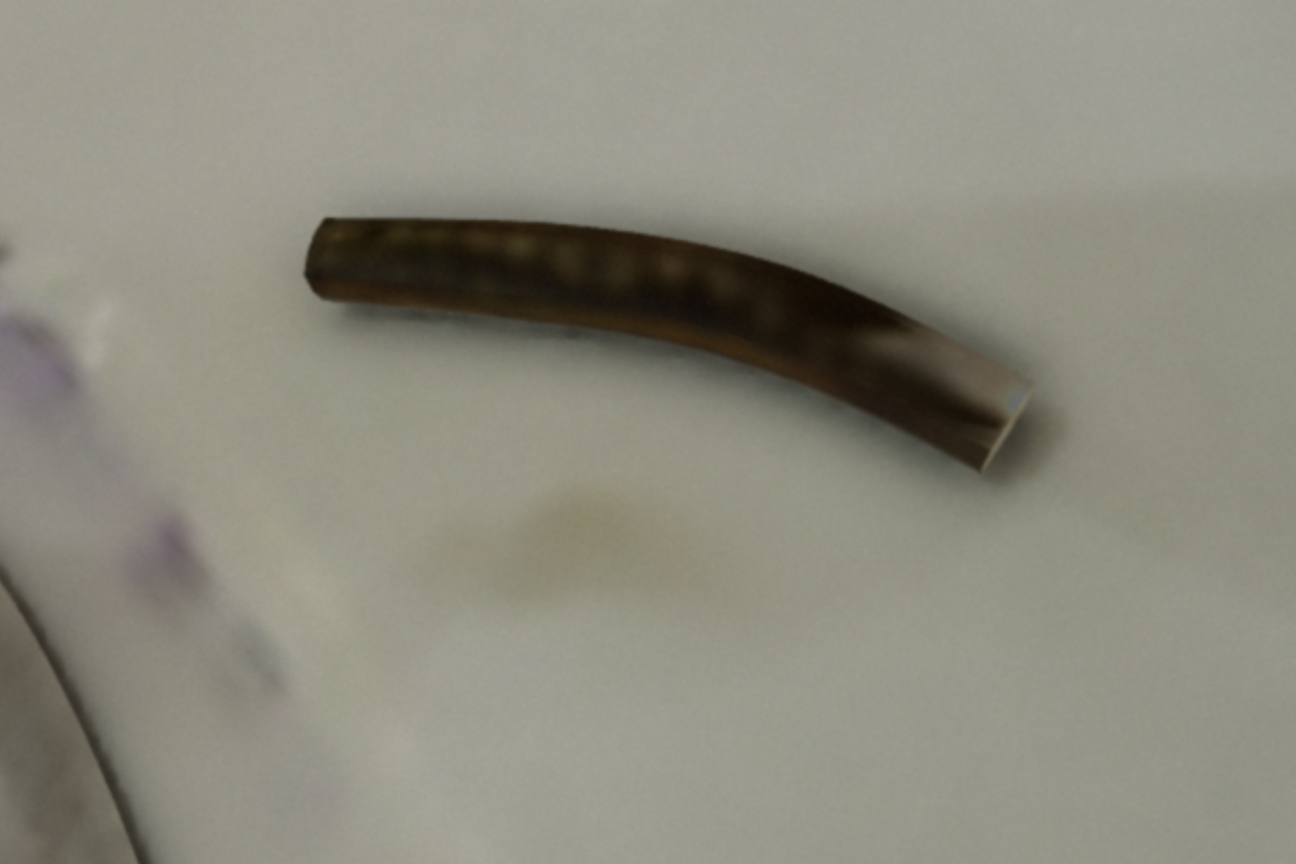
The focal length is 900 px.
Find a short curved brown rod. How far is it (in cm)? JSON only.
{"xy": [816, 328], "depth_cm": 9.2}
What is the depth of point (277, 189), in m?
0.127
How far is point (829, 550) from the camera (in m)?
0.092
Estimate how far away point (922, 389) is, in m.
0.088
